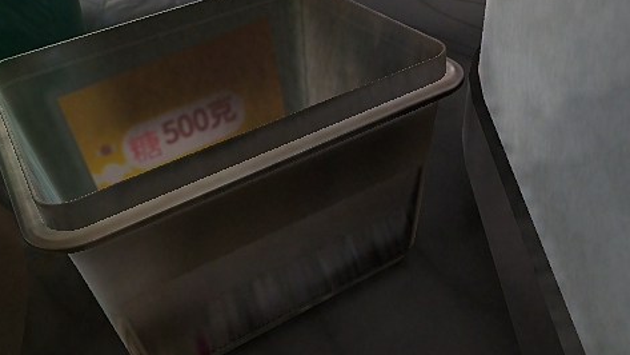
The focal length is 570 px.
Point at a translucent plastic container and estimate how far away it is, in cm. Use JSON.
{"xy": [225, 130], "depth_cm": 38.1}
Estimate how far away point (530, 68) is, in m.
0.21
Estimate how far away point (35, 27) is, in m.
0.55
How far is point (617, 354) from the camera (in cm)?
15.2
